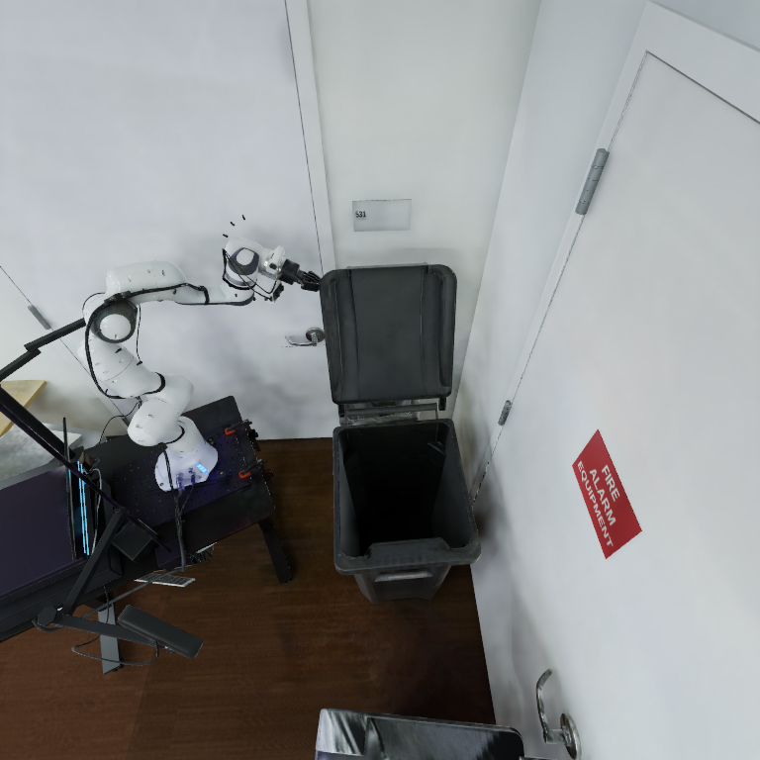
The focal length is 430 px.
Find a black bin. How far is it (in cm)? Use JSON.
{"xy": [428, 523], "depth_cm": 226.9}
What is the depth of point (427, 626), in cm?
197.3
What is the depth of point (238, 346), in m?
1.989
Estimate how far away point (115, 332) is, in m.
1.090
